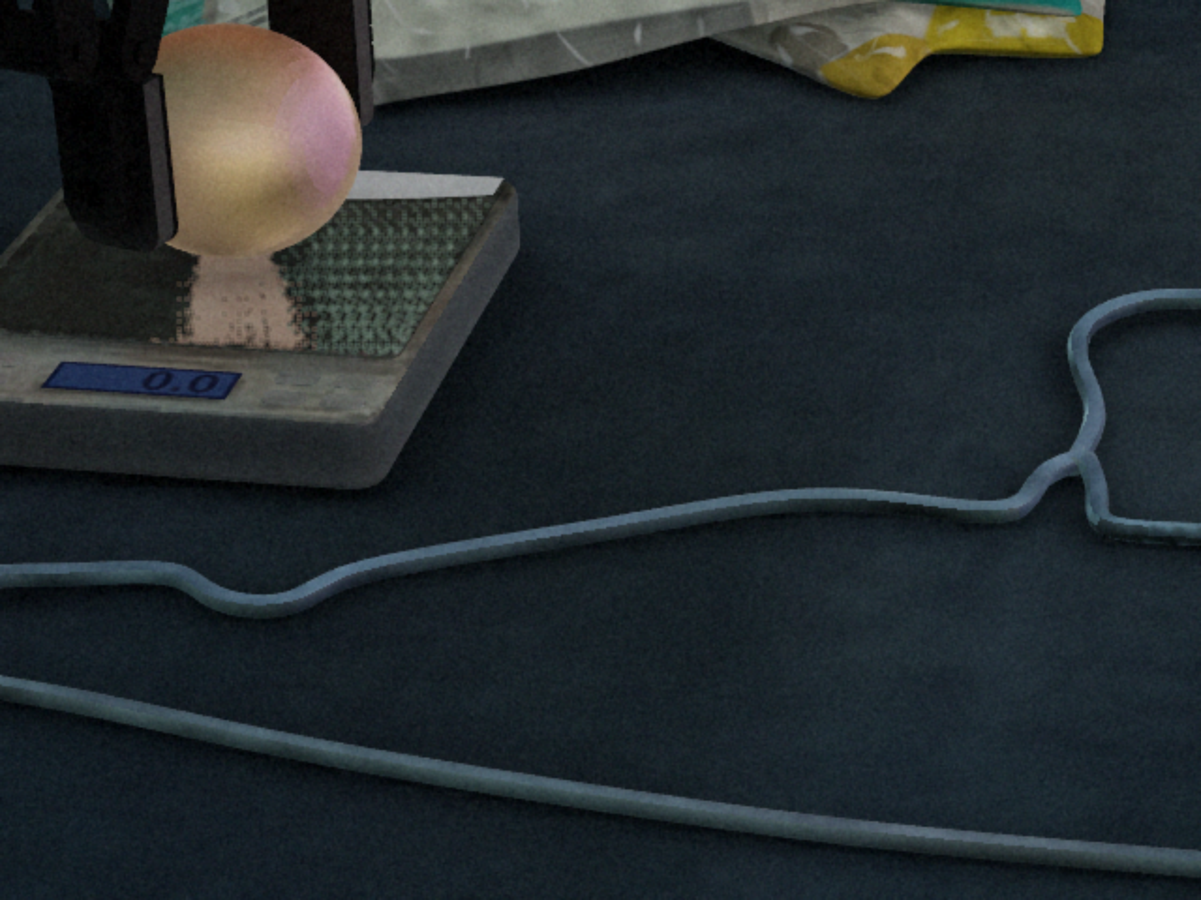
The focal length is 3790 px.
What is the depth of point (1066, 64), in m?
0.946
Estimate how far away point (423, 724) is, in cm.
66.7
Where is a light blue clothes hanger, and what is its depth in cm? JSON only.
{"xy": [1096, 494], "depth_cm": 72.5}
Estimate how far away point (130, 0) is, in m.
0.749
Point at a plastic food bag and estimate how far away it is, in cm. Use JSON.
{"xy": [851, 42], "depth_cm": 94.1}
